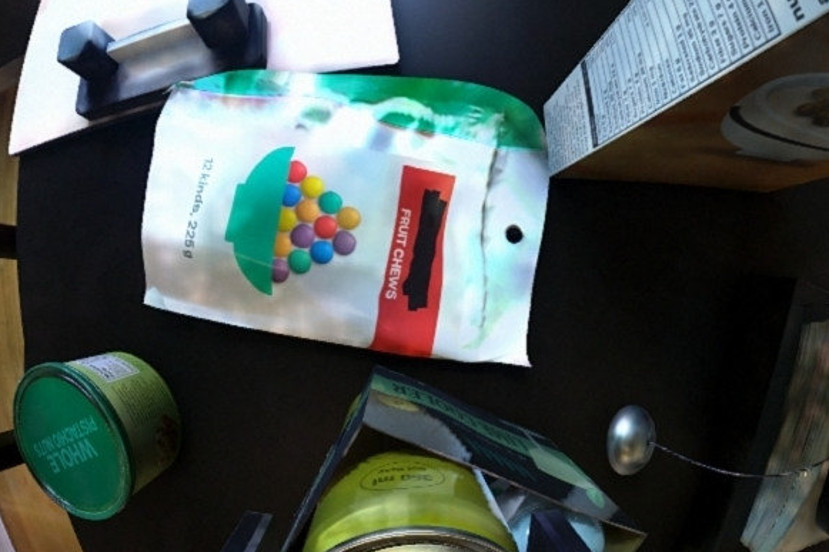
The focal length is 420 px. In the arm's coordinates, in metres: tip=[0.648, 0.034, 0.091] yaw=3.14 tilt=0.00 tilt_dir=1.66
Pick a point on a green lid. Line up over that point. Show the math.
Green lid: at (52, 417)
Where the gripper would land: (397, 419)
Error right in the picture ≈ -0.176 m
Error up in the picture ≈ -0.002 m
Picture right, in the arm's axes = (cos(yaw), sin(yaw)) = (cos(3.14), sin(3.14)) = (-1.000, 0.002)
Picture up, in the arm's axes = (-sin(yaw), cos(yaw)) = (-0.002, -1.000)
Move = error right × picture right + error up × picture up = -0.176 × (-1.000, 0.002) + (-0.002) × (-0.002, -1.000) = (0.176, 0.002) m
Goal = tip + move = (0.648, 0.034) + (0.176, 0.002) = (0.824, 0.036) m
Distance to move = √(0.176² + 0.002²) = 0.176 m
Lined up to begin with (within 0.02 m)? 0.176 ≥ 0.02, so no
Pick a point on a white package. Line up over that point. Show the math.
White package: at (403, 250)
Where the gripper would land: (397, 419)
Error right in the picture ≈ 0.003 m
Error up in the picture ≈ 0.088 m
Picture right, in the arm's axes = (cos(yaw), sin(yaw)) = (cos(3.14), sin(3.14)) = (-1.000, 0.002)
Picture up, in the arm's axes = (-sin(yaw), cos(yaw)) = (-0.002, -1.000)
Move = error right × picture right + error up × picture up = 0.003 × (-1.000, 0.002) + 0.088 × (-0.002, -1.000) = (-0.003, -0.088) m
Goal = tip + move = (0.648, 0.034) + (-0.003, -0.088) = (0.645, -0.054) m
Distance to move = √((-0.003)² + (-0.088)²) = 0.088 m
Lined up to begin with (within 0.02 m)? 0.088 ≥ 0.02, so no
